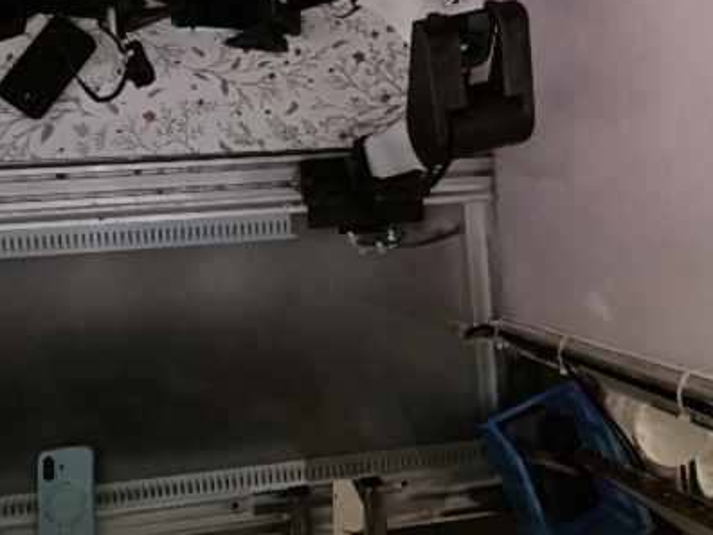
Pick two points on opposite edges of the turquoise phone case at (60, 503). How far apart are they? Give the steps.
Actual size ≈ 7.8 cm
Endpoints: (37, 503), (94, 503)
Apparent size = 94 - 37 = 57 px
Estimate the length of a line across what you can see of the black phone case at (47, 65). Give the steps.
Actual size ≈ 15.0 cm
Endpoints: (15, 107), (78, 27)
Apparent size = √((78 - 15)² + (107 - 27)²) = 102 px
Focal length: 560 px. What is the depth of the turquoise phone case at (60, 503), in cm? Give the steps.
Distance = focal length · actual size / apparent size = 560 · 7.8 / 57 = 76.6 cm
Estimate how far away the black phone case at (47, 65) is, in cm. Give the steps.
Distance = focal length · actual size / apparent size = 560 · 15.0 / 102 = 82.4 cm
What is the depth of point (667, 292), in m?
0.574
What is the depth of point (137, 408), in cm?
82.3
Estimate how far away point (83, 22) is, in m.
0.844
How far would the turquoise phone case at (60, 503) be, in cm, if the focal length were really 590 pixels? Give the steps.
Distance = focal length · actual size / apparent size = 590 · 7.8 / 57 = 80.7 cm
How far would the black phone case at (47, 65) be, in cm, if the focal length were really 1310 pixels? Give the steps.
Distance = focal length · actual size / apparent size = 1310 · 15.0 / 102 = 192.6 cm
